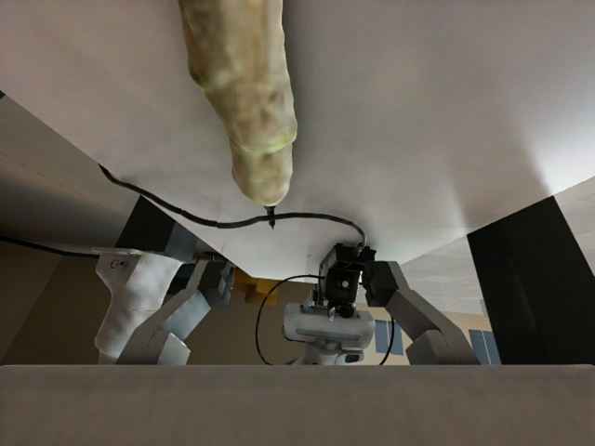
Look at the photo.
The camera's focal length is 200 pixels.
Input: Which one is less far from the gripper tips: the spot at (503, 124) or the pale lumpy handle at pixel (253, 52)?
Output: Between the spot at (503, 124) and the pale lumpy handle at pixel (253, 52), the end effector is closest to the pale lumpy handle at pixel (253, 52).
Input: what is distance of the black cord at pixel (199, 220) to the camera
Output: The range from the camera to the black cord at pixel (199, 220) is 16.6 cm.
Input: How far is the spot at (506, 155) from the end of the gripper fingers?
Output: The straight-line distance between the gripper tips and the spot at (506, 155) is 15.7 cm.
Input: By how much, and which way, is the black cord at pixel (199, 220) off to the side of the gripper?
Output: Taken left-right from the claw, the black cord at pixel (199, 220) is located 8.3 cm left.
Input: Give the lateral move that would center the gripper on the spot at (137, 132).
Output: Compared with the fingertips, the spot at (137, 132) sits off to the side by 11.8 cm left.
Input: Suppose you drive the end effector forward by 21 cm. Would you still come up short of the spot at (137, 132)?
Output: No
